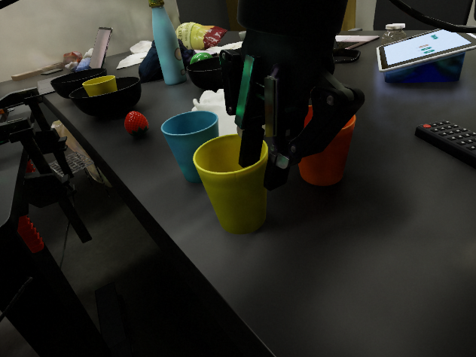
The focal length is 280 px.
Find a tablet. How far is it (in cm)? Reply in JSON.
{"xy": [437, 48], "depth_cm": 62.4}
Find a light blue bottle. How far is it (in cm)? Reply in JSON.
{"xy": [175, 62], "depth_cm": 87.5}
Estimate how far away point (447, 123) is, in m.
0.43
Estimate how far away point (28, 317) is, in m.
0.56
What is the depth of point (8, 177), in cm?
35.3
